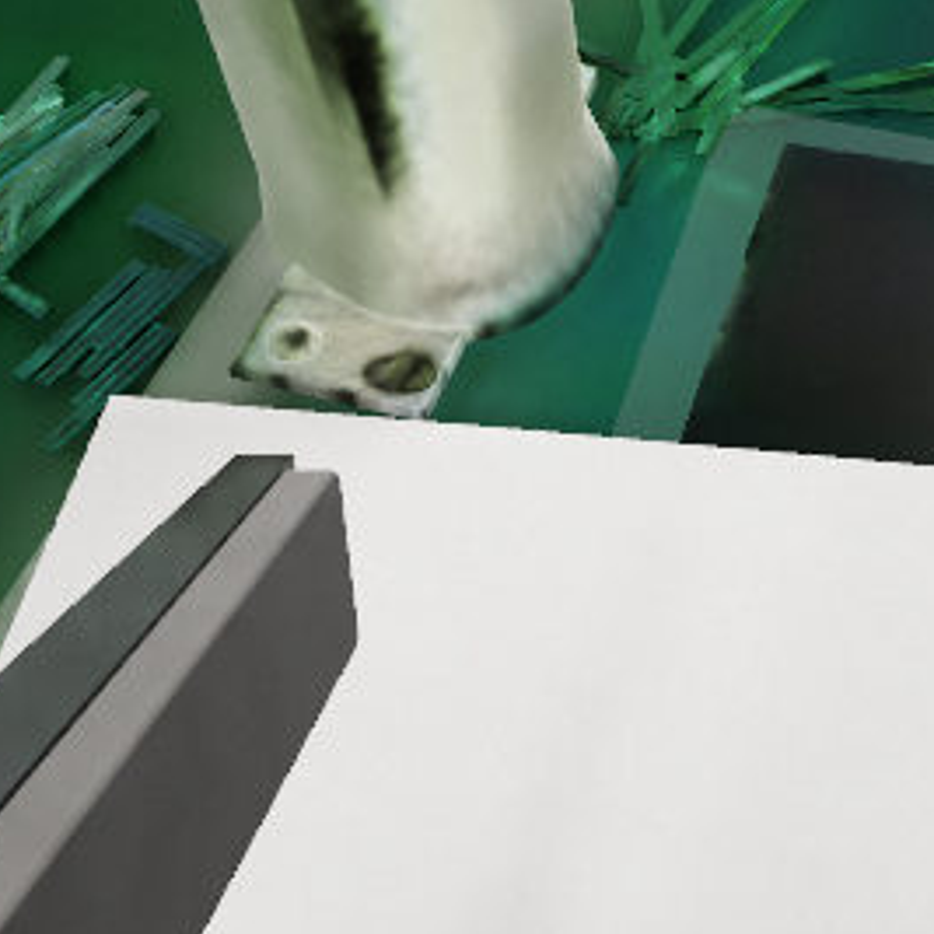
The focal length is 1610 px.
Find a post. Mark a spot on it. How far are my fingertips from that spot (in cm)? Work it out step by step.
Where the fingertips would meet: pixel (774, 550), depth ≈ 9.7 cm
Post: pixel (435, 89), depth ≈ 26.4 cm
Forward = object depth - fingertip depth = 26.4 - 9.7 = 16.7 cm
Right of the fingertips ≈ -4.5 cm
Down from the fingertips ≈ -8.8 cm
Straight-line distance = sqrt(forward^2 + right^2 + down^2) = sqrt(16.7^2 + (-4.5)^2 + (-8.8)^2) = 19.4 cm
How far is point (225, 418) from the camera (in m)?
0.293
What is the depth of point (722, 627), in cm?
26.7
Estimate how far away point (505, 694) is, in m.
0.261
